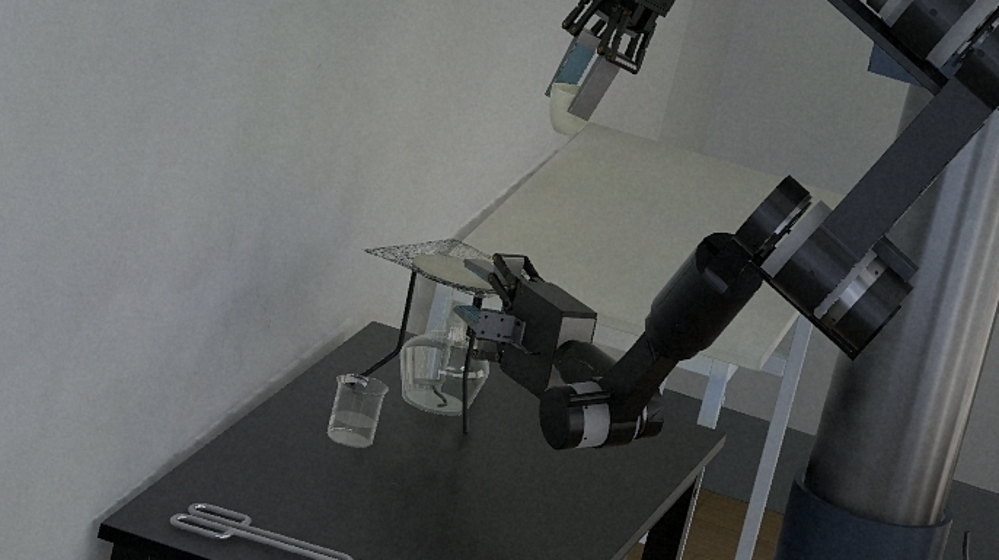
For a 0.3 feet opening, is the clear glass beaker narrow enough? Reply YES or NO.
YES
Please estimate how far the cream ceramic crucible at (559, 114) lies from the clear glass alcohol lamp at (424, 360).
1.2 feet
